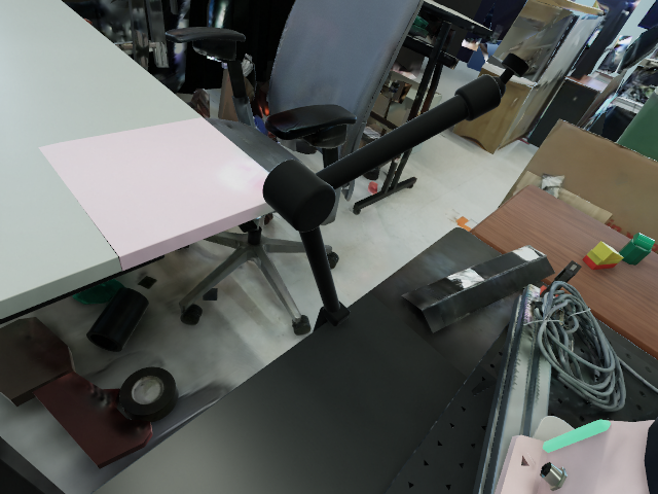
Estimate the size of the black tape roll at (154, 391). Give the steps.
True size ~ 15.9 cm
Edge pixels: (137, 370), (161, 418)
Size in the image = sqrt((161 - 137)**2 + (418 - 370)**2) = 54 px
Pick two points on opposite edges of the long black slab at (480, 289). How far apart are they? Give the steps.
True size ~ 6.3 cm
Edge pixels: (469, 267), (488, 304)
Size in the image = sqrt((488 - 469)**2 + (304 - 267)**2) = 42 px
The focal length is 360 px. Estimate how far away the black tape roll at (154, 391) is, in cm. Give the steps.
Depth = focal length * true size / size in the image = 360 * 15.9 / 54 = 106.0 cm
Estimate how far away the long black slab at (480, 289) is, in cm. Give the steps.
Depth = focal length * true size / size in the image = 360 * 6.3 / 42 = 54.0 cm
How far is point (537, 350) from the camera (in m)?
0.425
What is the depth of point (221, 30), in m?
1.145
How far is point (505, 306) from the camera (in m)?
0.528
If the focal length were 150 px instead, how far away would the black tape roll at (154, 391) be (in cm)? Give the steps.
Depth = focal length * true size / size in the image = 150 * 15.9 / 54 = 44.2 cm
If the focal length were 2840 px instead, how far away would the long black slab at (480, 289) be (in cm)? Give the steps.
Depth = focal length * true size / size in the image = 2840 * 6.3 / 42 = 426.0 cm
